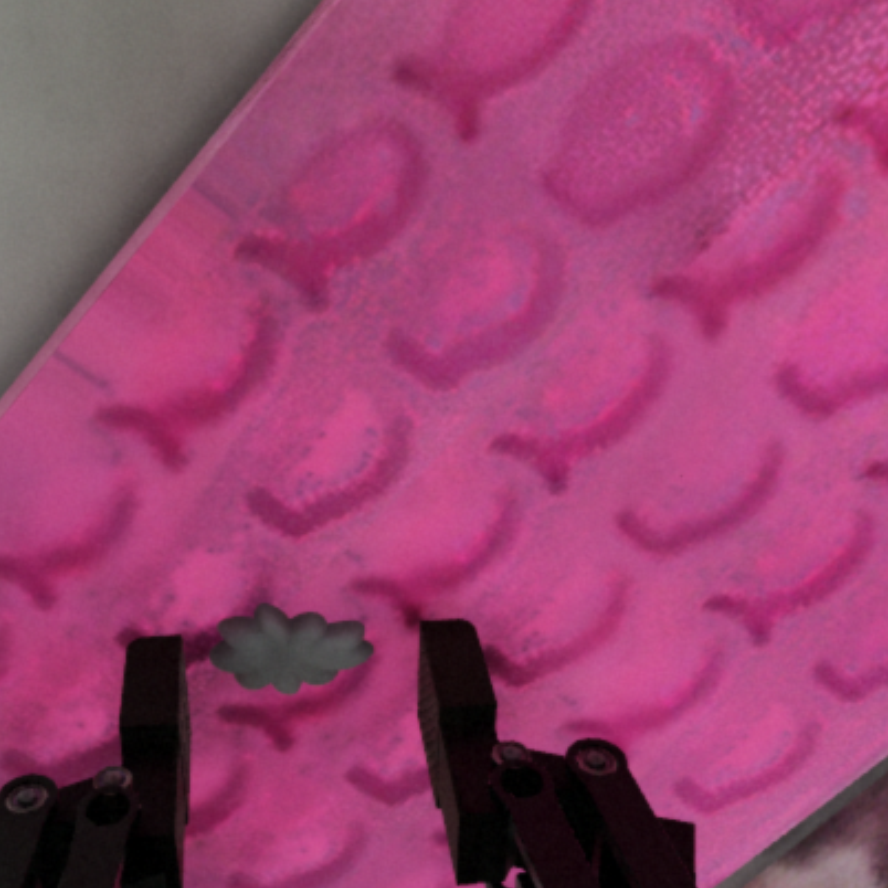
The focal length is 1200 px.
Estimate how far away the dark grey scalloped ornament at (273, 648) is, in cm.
18.3
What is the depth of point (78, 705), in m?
0.182
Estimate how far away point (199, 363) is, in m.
0.157
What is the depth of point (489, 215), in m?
0.150
